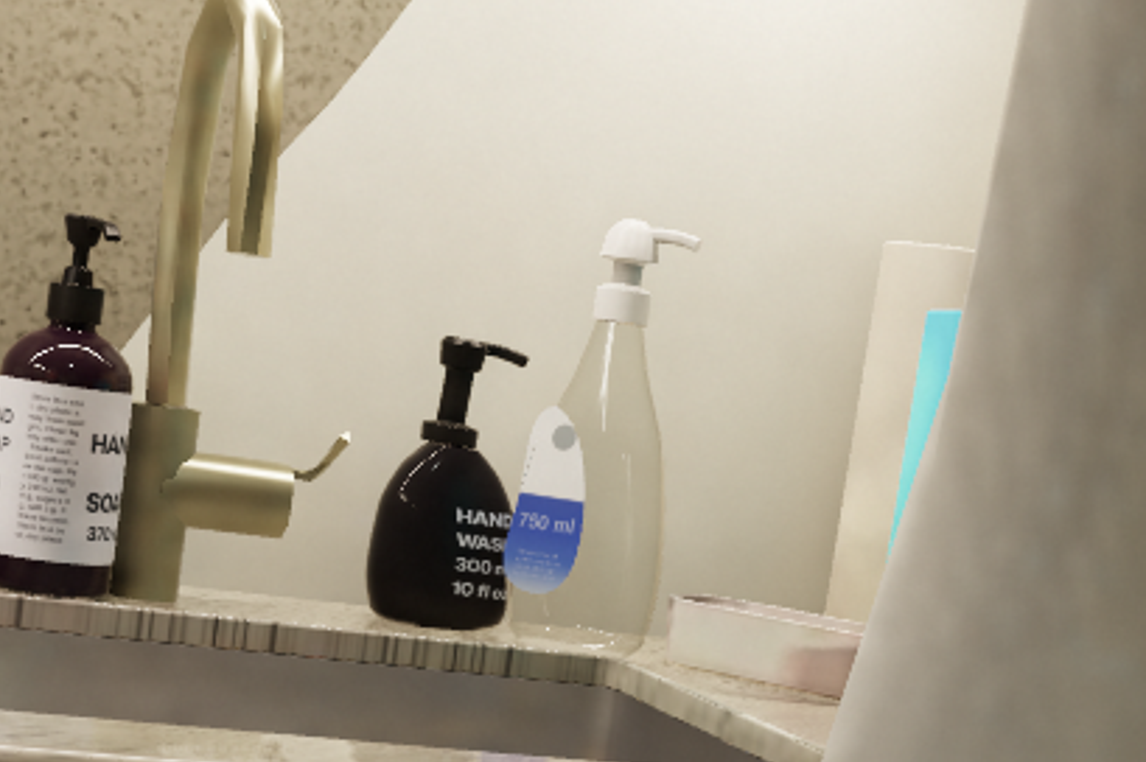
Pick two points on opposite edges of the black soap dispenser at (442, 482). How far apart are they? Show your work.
Physical size ≈ 7.1 cm
Edges: (389, 478), (504, 488)
Apparent size = √((504 - 389)² + (488 - 478)²) = 115 px
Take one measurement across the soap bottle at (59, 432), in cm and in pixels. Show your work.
Physical size ≈ 21.4 cm
Edges: (42, 596), (84, 215)
Apparent size = √((84 - 42)² + (596 - 215)²) = 383 px
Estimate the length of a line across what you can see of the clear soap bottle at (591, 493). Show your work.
Physical size ≈ 26.2 cm
Edges: (571, 652), (626, 218)
Apparent size = √((626 - 571)² + (652 - 218)²) = 437 px
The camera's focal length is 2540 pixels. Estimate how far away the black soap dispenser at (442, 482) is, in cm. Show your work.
Depth = focal length × physical size / apparent size = 2540 × 7.1 / 115 = 156.8 cm
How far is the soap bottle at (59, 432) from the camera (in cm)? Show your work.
Depth = focal length × physical size / apparent size = 2540 × 21.4 / 383 = 141.9 cm
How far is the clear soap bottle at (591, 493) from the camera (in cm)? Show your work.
Depth = focal length × physical size / apparent size = 2540 × 26.2 / 437 = 152.3 cm
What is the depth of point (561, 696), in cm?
155.1
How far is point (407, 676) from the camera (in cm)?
151.3
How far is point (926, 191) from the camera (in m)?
1.739
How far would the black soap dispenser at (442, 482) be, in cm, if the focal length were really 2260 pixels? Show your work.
Depth = focal length × physical size / apparent size = 2260 × 7.1 / 115 = 139.5 cm
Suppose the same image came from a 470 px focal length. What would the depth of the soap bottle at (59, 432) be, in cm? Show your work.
Depth = focal length × physical size / apparent size = 470 × 21.4 / 383 = 26.3 cm
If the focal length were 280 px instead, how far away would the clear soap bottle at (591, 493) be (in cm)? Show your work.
Depth = focal length × physical size / apparent size = 280 × 26.2 / 437 = 16.8 cm
